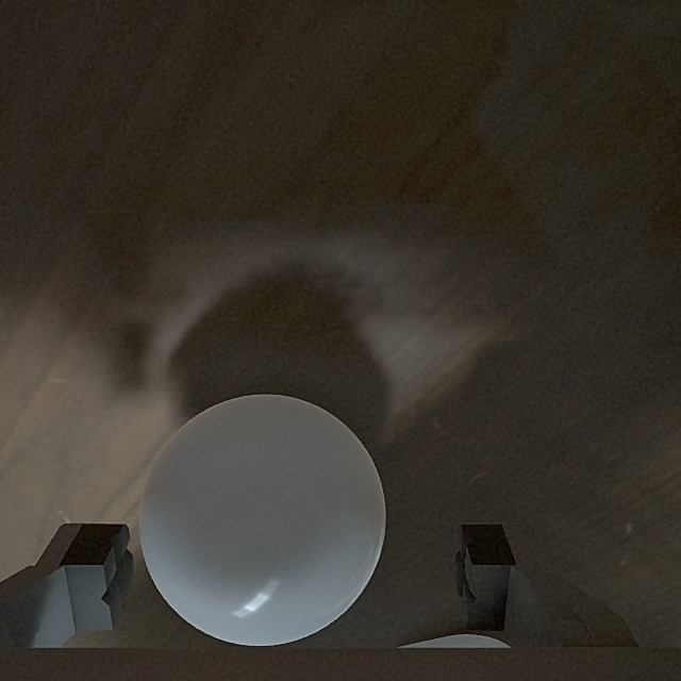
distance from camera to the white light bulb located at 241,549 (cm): 13.9
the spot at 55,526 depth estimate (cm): 23.1
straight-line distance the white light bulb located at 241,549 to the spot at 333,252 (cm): 6.7
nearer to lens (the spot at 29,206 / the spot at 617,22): spot at 617,22
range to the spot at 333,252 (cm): 15.2
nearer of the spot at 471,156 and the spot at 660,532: spot at 471,156
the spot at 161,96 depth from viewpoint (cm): 13.2
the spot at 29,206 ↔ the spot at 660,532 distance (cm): 20.0
